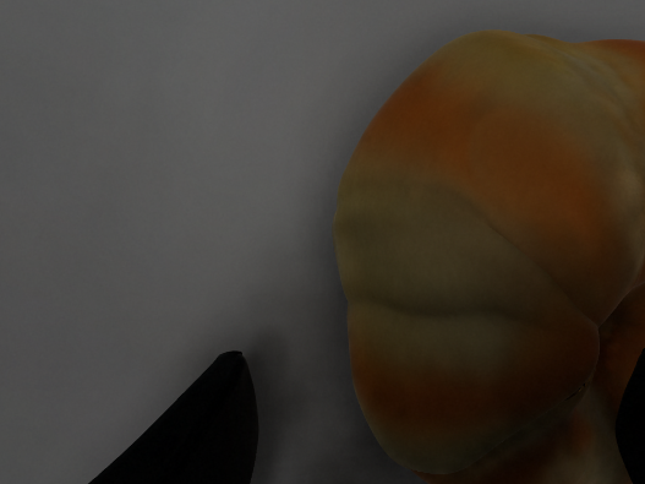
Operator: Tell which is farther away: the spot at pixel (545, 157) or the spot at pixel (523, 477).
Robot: spot at pixel (523, 477)
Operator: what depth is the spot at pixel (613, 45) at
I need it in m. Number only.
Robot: 0.089
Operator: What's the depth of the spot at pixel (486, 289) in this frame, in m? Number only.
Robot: 0.075
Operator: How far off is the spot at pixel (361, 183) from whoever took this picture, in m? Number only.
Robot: 0.089
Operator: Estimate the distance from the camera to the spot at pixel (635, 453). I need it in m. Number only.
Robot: 0.083
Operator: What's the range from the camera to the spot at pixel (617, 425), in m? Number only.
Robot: 0.091
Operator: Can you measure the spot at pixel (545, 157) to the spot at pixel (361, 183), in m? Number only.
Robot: 0.032
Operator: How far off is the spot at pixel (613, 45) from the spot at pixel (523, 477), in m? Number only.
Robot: 0.085
